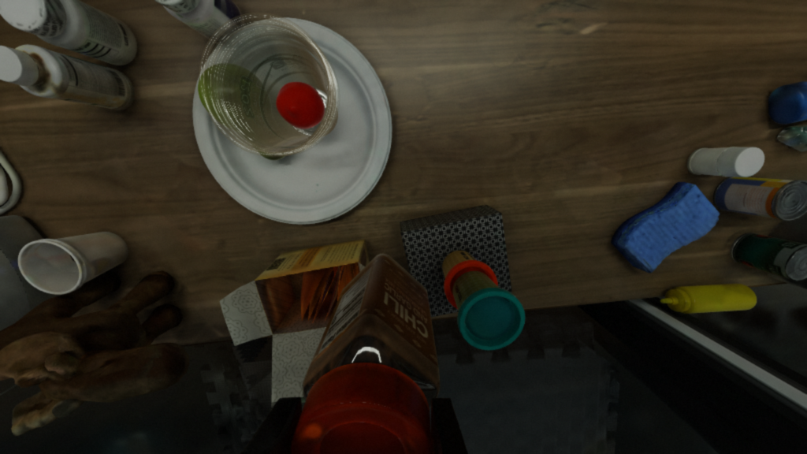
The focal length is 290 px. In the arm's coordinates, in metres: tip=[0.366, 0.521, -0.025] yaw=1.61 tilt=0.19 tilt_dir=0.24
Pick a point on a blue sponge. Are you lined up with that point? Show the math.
Blue sponge: at (673, 221)
Going straight down, the gripper lands at: (370, 389)
Error right in the picture ≈ 0.363 m
Error up in the picture ≈ 0.012 m
Picture right, in the arm's axes = (cos(yaw), sin(yaw)) = (cos(1.61), sin(1.61)) = (-0.039, 0.999)
Picture up, in the arm's axes = (-sin(yaw), cos(yaw)) = (-0.999, -0.039)
Move = error right * picture right + error up * picture up = 0.363 * (-0.039, 0.999) + 0.012 * (-0.999, -0.039) = (-0.026, 0.362) m
New position = tip + move = (0.366, 0.521) + (-0.026, 0.362) = (0.340, 0.883) m
Length of the move = sqrt((-0.026)^2 + 0.362^2) = 0.363 m
Lined up (within 0.02 m)? 0.363 >= 0.02, so no
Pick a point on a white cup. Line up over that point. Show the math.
White cup: at (58, 273)
Going straight down, the gripper lands at: (370, 389)
Error right in the picture ≈ -0.373 m
Error up in the picture ≈ -0.037 m (as if seen from straight overhead; perspective puts the point's pixel above the landing spot)
Picture right, in the arm's axes = (cos(yaw), sin(yaw)) = (cos(1.61), sin(1.61)) = (-0.039, 0.999)
Picture up, in the arm's axes = (-sin(yaw), cos(yaw)) = (-0.999, -0.039)
Move = error right * picture right + error up * picture up = -0.373 * (-0.039, 0.999) + (-0.037) * (-0.999, -0.039) = (0.052, -0.371) m
New position = tip + move = (0.366, 0.521) + (0.052, -0.371) = (0.418, 0.150) m
Length of the move = sqrt(0.052^2 + (-0.371)^2) = 0.375 m
Lined up already (within 0.02 m)? 0.375 >= 0.02, so no
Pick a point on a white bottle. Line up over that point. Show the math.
White bottle: at (104, 41)
Going straight down, the gripper lands at: (370, 389)
Error right in the picture ≈ -0.269 m
Error up in the picture ≈ 0.201 m
Picture right, in the arm's axes = (cos(yaw), sin(yaw)) = (cos(1.61), sin(1.61)) = (-0.039, 0.999)
Picture up, in the arm's axes = (-sin(yaw), cos(yaw)) = (-0.999, -0.039)
Move = error right * picture right + error up * picture up = -0.269 * (-0.039, 0.999) + 0.201 * (-0.999, -0.039) = (-0.190, -0.277) m
New position = tip + move = (0.366, 0.521) + (-0.190, -0.277) = (0.176, 0.244) m
Length of the move = sqrt((-0.190)^2 + (-0.277)^2) = 0.336 m
Lined up already (within 0.02 m)? 0.336 >= 0.02, so no
